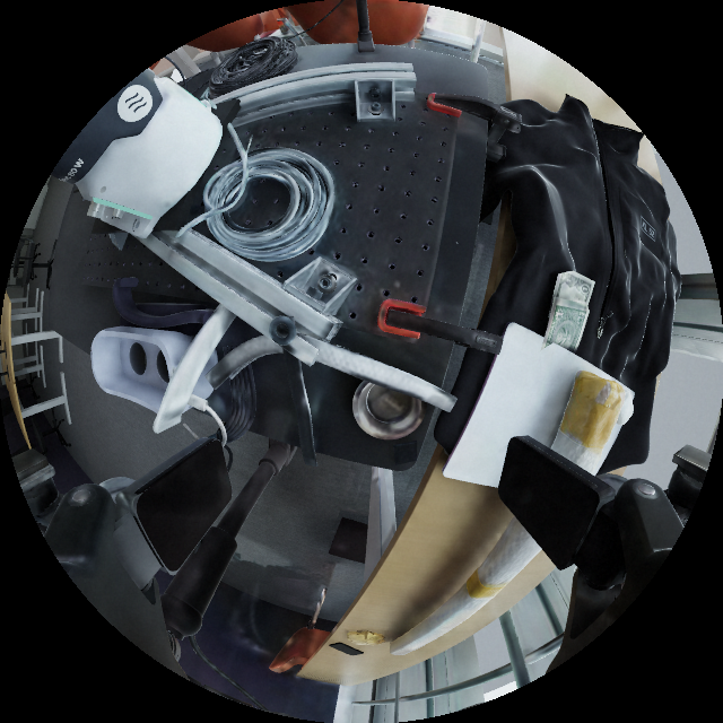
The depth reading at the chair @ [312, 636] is 88.4 centimeters.
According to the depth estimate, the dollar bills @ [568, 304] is 21.5 centimeters from the camera.
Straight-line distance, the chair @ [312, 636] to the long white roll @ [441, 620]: 148.2 centimeters.
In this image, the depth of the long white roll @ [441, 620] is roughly 28.5 centimeters.
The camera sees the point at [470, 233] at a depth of 20.8 centimeters.
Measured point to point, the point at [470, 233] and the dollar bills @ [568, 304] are 14.6 centimeters apart.
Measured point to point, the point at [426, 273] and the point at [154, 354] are 31.2 centimeters apart.
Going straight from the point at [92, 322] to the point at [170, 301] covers 26.2 centimeters.
